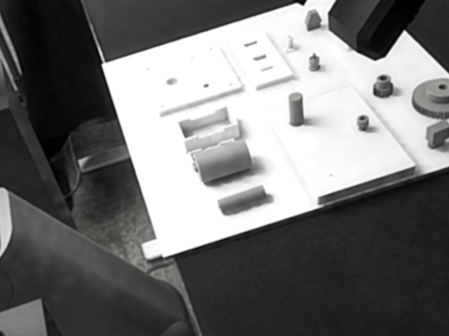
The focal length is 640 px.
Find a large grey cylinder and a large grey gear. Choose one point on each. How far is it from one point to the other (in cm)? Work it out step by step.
Large grey cylinder: pixel (218, 167), depth ≈ 68.6 cm
Large grey gear: pixel (441, 91), depth ≈ 69.7 cm
Gap in the image plane ≈ 25.9 cm
Depth gap = 69.7 − 68.6 = 1.1 cm
Total distance = √(gap in the image plane² + depth gap²) = √(25.9² + 1.1²) = 25.9 cm
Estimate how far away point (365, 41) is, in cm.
39.0
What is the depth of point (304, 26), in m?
0.869
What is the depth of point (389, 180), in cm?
64.9
